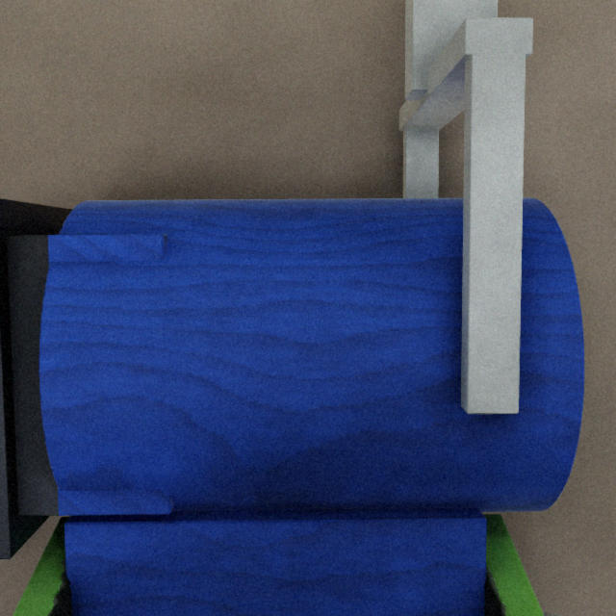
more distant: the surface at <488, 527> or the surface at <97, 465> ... surface at <488, 527>
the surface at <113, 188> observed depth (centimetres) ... 18.6
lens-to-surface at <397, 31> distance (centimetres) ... 18.3
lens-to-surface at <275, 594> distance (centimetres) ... 12.7
